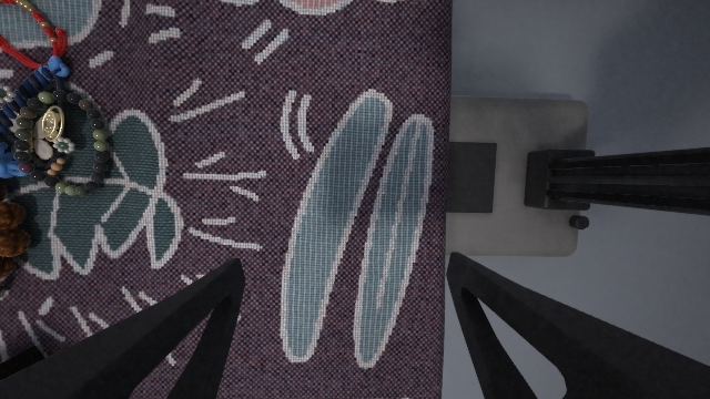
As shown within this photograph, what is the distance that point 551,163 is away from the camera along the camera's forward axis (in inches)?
26.81

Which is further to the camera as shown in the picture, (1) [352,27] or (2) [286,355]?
(2) [286,355]

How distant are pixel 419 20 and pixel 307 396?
31.4cm

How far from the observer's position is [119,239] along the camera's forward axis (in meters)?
0.210

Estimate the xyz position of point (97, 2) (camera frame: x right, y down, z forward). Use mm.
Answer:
(-185, -142, 196)

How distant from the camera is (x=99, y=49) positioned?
7.81 inches

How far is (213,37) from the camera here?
0.658ft

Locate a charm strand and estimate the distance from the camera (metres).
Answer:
[50,129], 0.187 metres

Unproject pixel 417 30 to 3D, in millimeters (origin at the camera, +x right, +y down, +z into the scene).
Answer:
(48, -128, 207)

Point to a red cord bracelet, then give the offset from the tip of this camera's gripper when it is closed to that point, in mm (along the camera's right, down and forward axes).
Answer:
(54, 41), offset (-210, -141, 75)

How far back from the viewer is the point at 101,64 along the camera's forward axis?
0.654 ft

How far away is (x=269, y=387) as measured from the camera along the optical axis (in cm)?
22.6

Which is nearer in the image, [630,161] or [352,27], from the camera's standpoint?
[352,27]

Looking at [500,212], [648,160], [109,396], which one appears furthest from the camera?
[500,212]

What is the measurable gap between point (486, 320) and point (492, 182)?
0.757 m

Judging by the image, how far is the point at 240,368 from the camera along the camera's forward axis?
22.1 cm

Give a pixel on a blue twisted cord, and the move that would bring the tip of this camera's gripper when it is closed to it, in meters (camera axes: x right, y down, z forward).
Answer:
[39, 83], offset (-0.218, -0.110, 0.072)

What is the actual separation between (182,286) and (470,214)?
0.739 meters

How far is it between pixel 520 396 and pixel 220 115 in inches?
9.14

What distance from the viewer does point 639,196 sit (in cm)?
47.8
